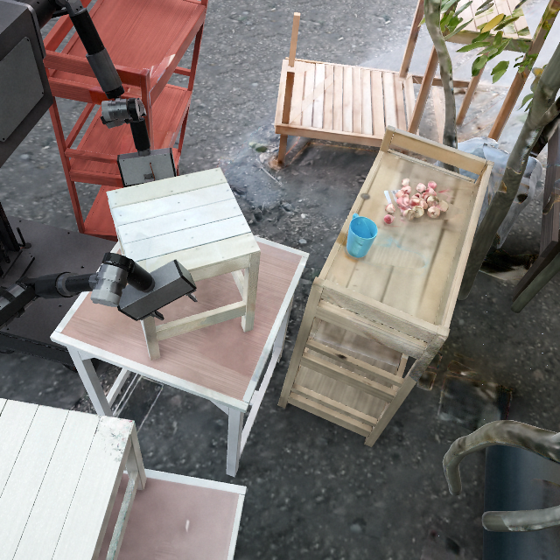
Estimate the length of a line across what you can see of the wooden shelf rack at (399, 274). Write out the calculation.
Real size ≈ 112.6 cm
Edge pixels: (339, 426), (439, 142)
Size in the image = √((439 - 339)² + (426 - 142)²) = 301 px
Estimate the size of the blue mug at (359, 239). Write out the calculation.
Real size ≈ 12.8 cm
Edge pixels: (353, 256), (367, 217)
Size in the image = √((367 - 353)² + (256 - 217)²) = 41 px
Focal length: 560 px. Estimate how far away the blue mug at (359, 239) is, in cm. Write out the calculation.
Depth = focal length · real size / size in the image = 560 · 12.8 / 41 = 174.8 cm
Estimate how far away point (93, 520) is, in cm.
97.7
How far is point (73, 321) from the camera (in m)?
1.64
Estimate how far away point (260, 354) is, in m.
1.64
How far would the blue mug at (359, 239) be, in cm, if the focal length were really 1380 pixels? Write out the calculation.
Depth = focal length · real size / size in the image = 1380 · 12.8 / 41 = 430.8 cm
